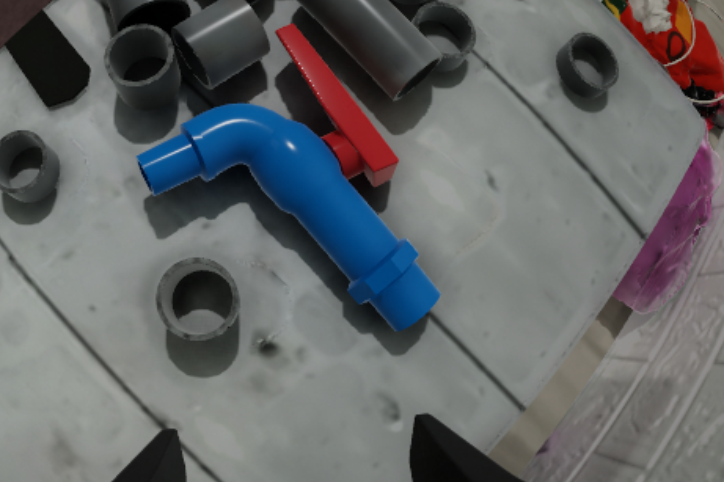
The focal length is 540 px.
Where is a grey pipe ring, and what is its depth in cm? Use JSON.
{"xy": [117, 55], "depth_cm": 18.0}
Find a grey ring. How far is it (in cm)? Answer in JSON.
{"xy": [192, 262], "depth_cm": 16.2}
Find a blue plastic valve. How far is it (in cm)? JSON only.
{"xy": [325, 198], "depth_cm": 16.8}
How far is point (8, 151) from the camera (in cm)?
17.9
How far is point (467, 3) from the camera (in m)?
0.21
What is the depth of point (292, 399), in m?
0.18
